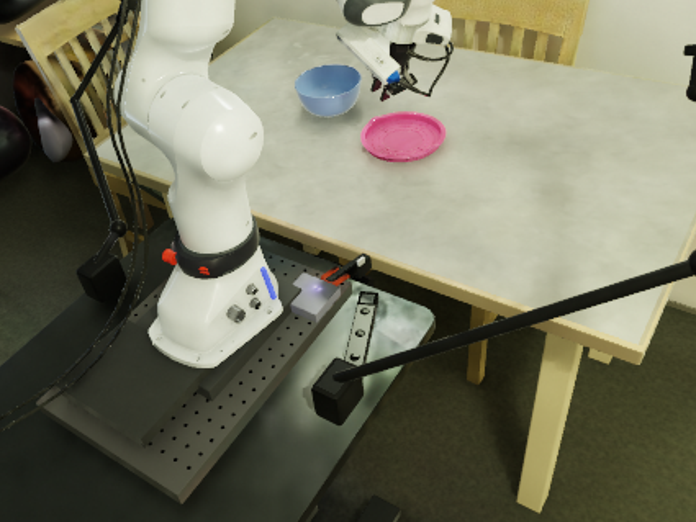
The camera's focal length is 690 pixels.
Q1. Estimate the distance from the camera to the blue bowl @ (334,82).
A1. 1.61 meters

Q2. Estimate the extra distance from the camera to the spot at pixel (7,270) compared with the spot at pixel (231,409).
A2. 1.42 meters

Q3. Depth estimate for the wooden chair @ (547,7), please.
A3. 1.64 meters

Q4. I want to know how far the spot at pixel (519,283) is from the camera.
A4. 1.14 meters

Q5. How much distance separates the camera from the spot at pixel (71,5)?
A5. 1.91 meters

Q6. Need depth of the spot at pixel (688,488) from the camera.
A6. 1.67 meters

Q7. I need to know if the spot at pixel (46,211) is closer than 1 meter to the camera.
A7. Nope

